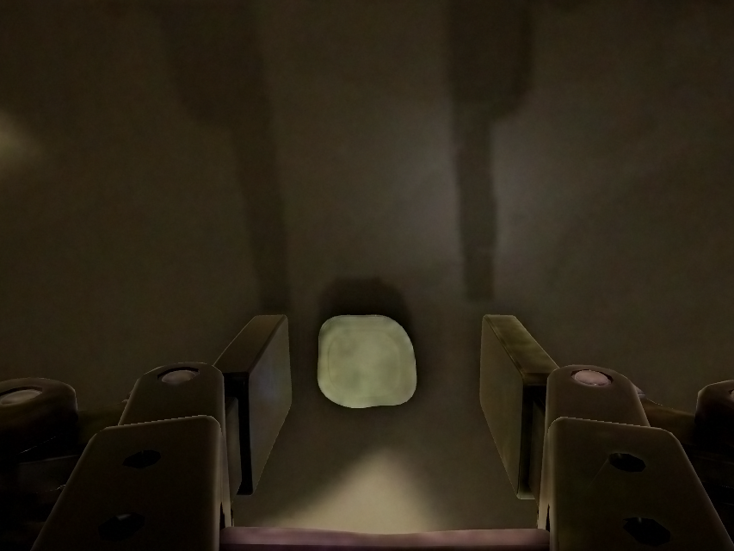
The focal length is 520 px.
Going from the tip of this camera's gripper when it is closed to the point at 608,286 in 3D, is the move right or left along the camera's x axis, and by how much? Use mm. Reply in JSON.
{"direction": "right", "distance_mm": 56}

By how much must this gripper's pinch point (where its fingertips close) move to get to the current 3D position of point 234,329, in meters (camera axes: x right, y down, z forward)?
(-0.037, -0.005, 0.011)

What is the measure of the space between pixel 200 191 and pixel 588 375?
95 millimetres

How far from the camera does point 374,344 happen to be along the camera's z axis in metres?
0.125

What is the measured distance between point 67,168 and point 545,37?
0.116 metres

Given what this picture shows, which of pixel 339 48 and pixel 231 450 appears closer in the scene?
pixel 231 450

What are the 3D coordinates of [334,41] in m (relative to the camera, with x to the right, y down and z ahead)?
(-0.007, -0.053, 0.120)

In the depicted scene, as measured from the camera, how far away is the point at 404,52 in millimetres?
120

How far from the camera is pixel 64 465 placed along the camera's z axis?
0.219ft

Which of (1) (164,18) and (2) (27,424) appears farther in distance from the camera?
(1) (164,18)

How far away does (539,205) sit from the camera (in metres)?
0.125

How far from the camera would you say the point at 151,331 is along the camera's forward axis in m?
0.133

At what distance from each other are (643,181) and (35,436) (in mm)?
129

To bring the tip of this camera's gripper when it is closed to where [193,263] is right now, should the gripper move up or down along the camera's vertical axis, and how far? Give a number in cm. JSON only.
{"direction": "up", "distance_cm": 2.2}

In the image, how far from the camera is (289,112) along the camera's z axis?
123mm

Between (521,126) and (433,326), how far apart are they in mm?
53

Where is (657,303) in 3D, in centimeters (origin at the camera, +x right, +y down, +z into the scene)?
(7.3, 0.7, 12.8)

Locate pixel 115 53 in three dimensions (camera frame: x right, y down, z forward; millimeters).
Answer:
(-57, -51, 121)

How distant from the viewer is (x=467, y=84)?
0.121 meters

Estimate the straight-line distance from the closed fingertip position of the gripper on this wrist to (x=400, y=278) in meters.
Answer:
0.020

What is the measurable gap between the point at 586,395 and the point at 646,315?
7.6cm

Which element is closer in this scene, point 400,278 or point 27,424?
point 27,424

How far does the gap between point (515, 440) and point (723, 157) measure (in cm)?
8.9

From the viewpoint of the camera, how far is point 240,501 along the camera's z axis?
0.140 metres

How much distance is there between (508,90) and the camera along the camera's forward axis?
0.121 meters
